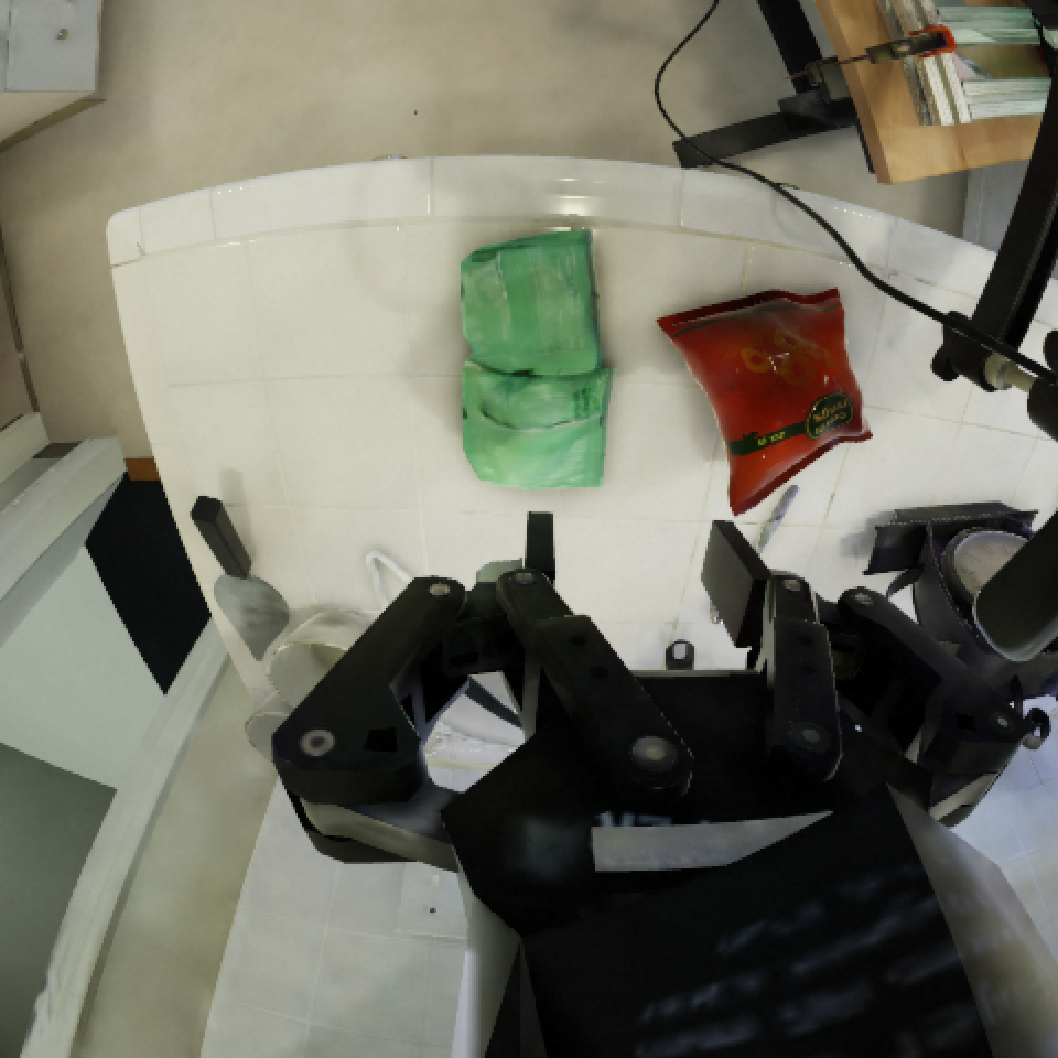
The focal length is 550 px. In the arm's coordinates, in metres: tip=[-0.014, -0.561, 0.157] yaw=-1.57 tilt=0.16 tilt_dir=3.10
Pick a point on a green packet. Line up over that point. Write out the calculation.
Green packet: pixel (512, 386)
Where the gripper would land: (589, 352)
Error right in the image ≈ -0.048 m
Error up in the image ≈ -0.025 m
Image right, in the arm's axes = (cos(yaw), sin(yaw)) = (cos(-1.57), sin(-1.57)) = (0.001, -1.000)
Image up, in the arm's axes = (-sin(yaw), cos(yaw)) = (1.000, 0.001)
Move = error right * image right + error up * image up = -0.048 * (0.001, -1.000) + (-0.025) * (1.000, 0.001) = (-0.025, 0.048) m
Goal = tip + move = (-0.014, -0.561) + (-0.025, 0.048) = (-0.039, -0.513) m
Distance to move = sqrt((-0.025)^2 + 0.048^2) = 0.054 m
Lined up to begin with (within 0.02 m)? 0.054 >= 0.02, so no
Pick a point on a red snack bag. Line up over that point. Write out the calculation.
Red snack bag: pixel (774, 371)
Where the gripper would land: (589, 352)
Error right in the image ≈ 0.103 m
Error up in the image ≈ 0.015 m, after correcting for the viewing angle (in raw pixels, the point is below the landing spot)
Image right, in the arm's axes = (cos(yaw), sin(yaw)) = (cos(-1.57), sin(-1.57)) = (0.001, -1.000)
Image up, in the arm's axes = (-sin(yaw), cos(yaw)) = (1.000, 0.001)
Move = error right * image right + error up * image up = 0.103 * (0.001, -1.000) + 0.015 * (1.000, 0.001) = (0.015, -0.103) m
Goal = tip + move = (-0.014, -0.561) + (0.015, -0.103) = (0.001, -0.664) m
Distance to move = sqrt(0.015^2 + (-0.103)^2) = 0.104 m
Lined up to begin with (within 0.02 m)? 0.104 >= 0.02, so no
